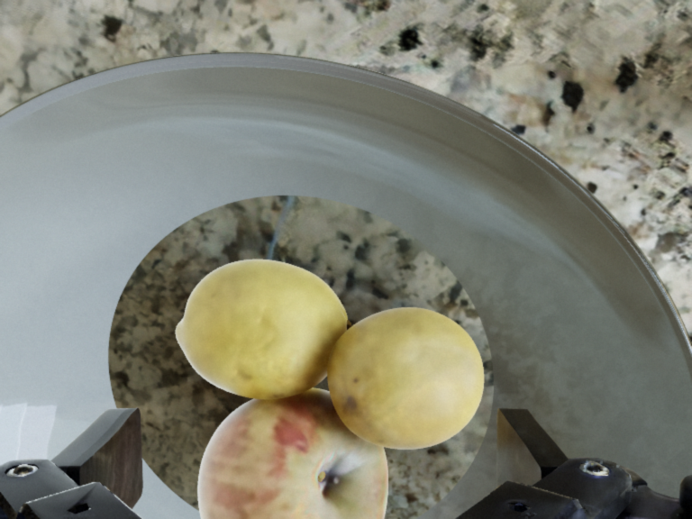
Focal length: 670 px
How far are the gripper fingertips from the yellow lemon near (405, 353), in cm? Approx. 7.8 centimeters.
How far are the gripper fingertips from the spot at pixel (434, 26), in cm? Approx. 17.5 centimeters.
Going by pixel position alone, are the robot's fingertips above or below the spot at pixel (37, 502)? Above.
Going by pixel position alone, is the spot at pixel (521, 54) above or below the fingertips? Above.
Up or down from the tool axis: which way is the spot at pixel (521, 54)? Up.
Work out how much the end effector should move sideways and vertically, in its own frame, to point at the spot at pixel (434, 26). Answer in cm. 4.2 centimeters right and 13.0 centimeters up.
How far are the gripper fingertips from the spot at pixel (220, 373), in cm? Approx. 9.6 centimeters.
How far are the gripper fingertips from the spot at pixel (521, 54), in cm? Approx. 17.9 centimeters.
